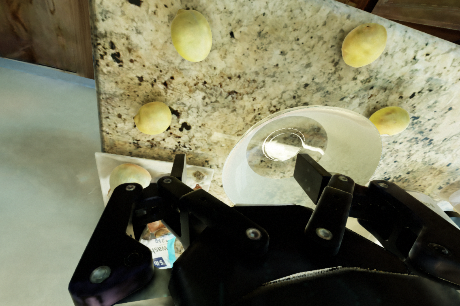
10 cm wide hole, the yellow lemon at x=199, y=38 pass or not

Yep

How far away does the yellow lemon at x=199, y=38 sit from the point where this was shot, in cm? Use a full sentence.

Seen from the camera, the yellow lemon at x=199, y=38 lies at a depth of 29.4 cm.

